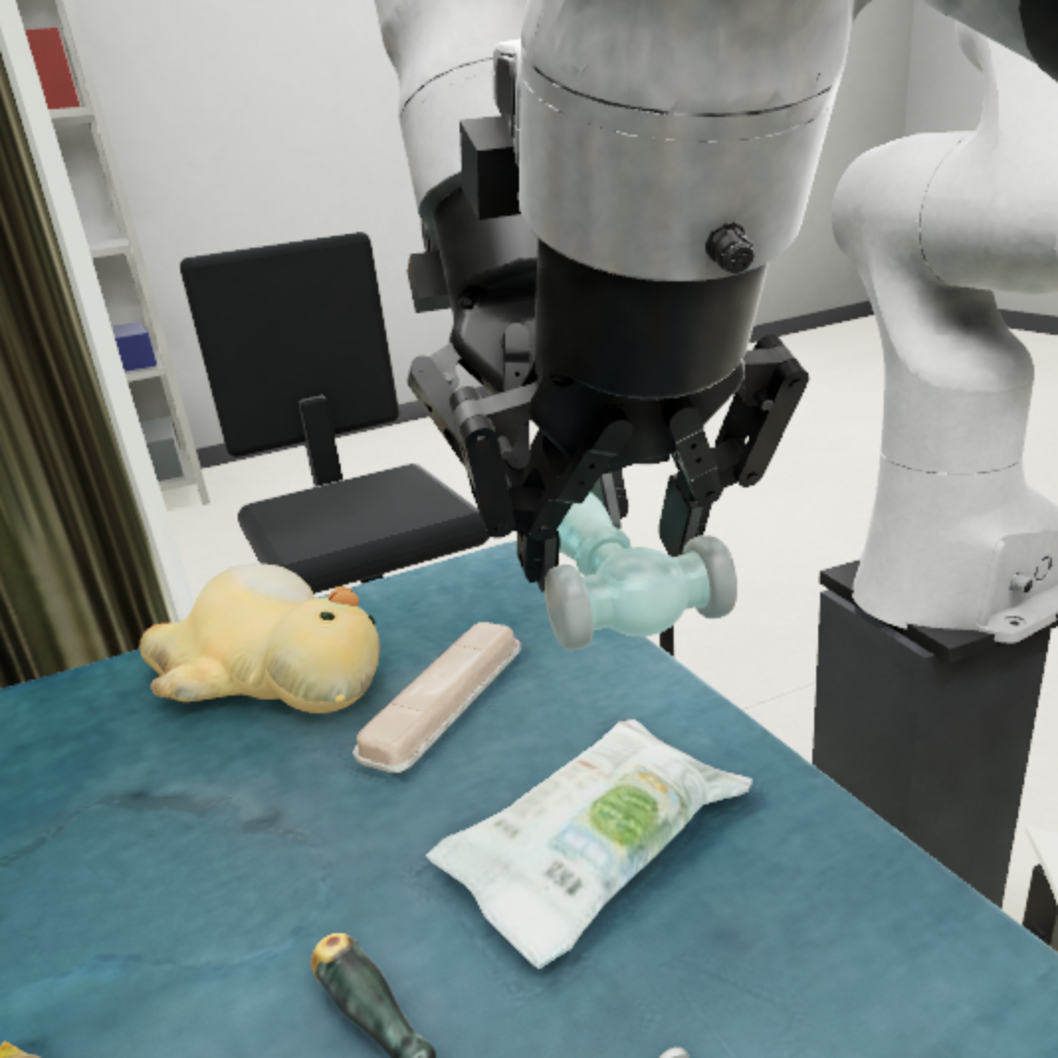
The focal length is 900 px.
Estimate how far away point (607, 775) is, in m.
0.586
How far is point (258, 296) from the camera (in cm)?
185.2
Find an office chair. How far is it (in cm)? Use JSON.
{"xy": [268, 385], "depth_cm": 192.5}
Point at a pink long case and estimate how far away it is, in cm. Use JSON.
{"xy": [430, 708], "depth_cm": 71.7}
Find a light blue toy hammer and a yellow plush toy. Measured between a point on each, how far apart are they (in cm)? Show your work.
Light blue toy hammer: at (627, 599), depth: about 35.1 cm
Yellow plush toy: at (300, 634), depth: about 73.6 cm
Difference across the image: about 22.7 cm
Depth difference = 73.6 - 35.1 = 38.5 cm
Total distance = sqrt(difference across the image^2 + depth difference^2) = sqrt(22.7^2 + 38.5^2) = 44.7 cm
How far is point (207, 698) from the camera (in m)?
0.783
